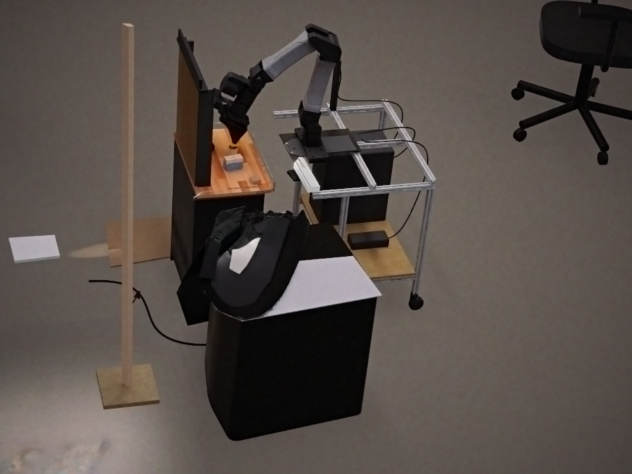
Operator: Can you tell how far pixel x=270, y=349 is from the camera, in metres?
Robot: 4.35
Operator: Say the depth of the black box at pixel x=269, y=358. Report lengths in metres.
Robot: 4.37
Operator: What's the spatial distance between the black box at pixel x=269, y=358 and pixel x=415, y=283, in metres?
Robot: 0.88
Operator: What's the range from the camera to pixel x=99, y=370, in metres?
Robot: 4.71
